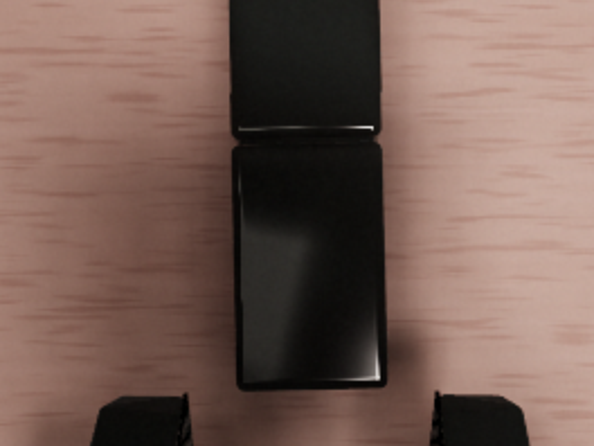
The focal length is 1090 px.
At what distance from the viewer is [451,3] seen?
0.528 ft

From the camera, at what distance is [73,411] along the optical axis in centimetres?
15.9

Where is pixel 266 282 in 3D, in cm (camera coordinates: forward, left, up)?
(13.9, 0.4, -0.8)

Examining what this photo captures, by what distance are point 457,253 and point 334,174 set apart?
28mm

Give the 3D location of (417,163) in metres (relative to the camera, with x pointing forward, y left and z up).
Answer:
(0.159, -0.018, 0.009)

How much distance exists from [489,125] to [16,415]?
0.08m

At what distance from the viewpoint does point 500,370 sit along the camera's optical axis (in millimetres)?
157

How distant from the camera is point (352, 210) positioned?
0.14 m

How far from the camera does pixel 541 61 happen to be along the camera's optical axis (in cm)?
16.0

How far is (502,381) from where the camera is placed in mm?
157

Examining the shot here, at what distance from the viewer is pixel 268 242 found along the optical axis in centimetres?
13.9

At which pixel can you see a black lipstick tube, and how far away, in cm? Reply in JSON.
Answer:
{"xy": [277, 224], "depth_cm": 14.0}

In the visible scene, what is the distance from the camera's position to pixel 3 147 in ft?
0.53

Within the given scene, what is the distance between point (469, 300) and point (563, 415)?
0.02 metres

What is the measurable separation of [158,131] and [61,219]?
19 mm
